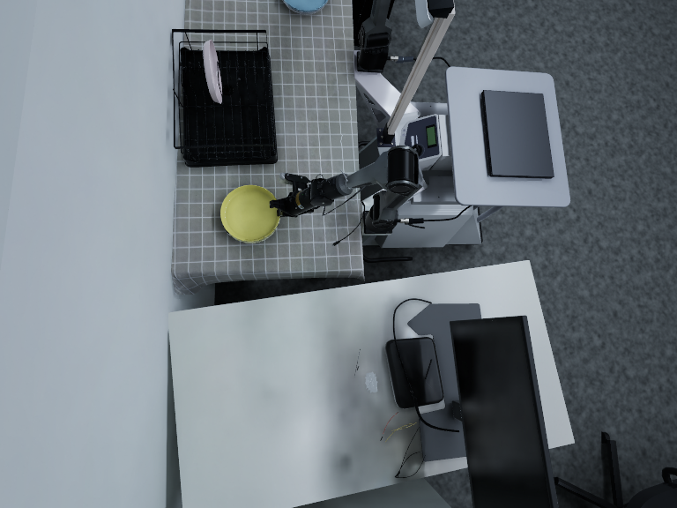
how far between point column 260, row 131 and the yellow plate at column 240, row 210
Answer in a sentence.
=> It's about 0.28 m.
What distance separates the laptop computer at column 521, row 140 from the pink plate at column 212, row 66? Answer in a sentence.
=> The distance is about 1.07 m.
How far is point column 527, row 432 to the black rounded box at column 419, row 361? Tell me briefly.
=> Just about 0.45 m.
